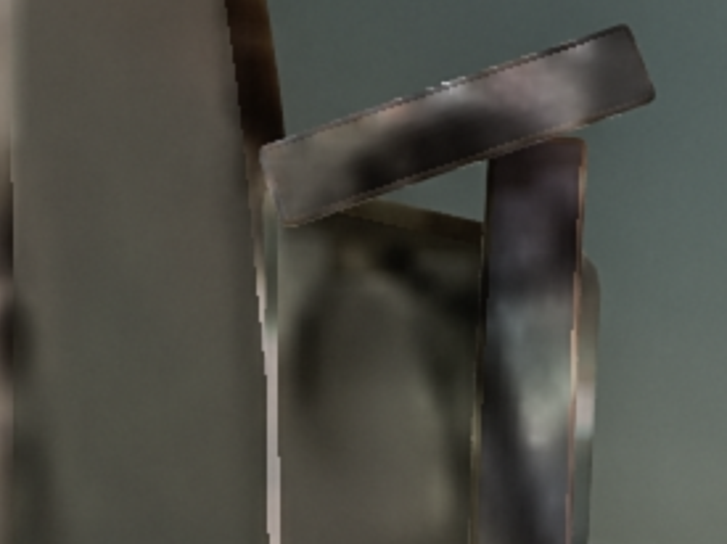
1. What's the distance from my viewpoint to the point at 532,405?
About 13.5 centimeters
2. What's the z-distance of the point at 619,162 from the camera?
About 22.5 centimeters
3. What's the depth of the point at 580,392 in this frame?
About 13.7 centimeters
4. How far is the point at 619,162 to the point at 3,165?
About 10.4 centimeters
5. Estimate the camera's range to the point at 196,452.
About 13.6 centimeters
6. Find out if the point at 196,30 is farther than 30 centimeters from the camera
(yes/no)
No
